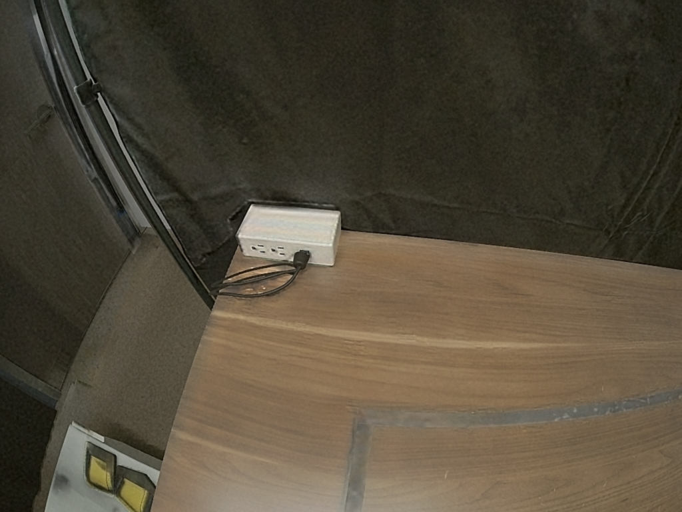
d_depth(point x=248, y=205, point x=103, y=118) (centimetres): 16.4
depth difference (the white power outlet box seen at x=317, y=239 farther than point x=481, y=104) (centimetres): 12.2
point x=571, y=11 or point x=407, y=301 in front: point x=571, y=11
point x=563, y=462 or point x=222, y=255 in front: point x=563, y=462
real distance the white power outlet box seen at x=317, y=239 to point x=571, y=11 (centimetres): 41.7
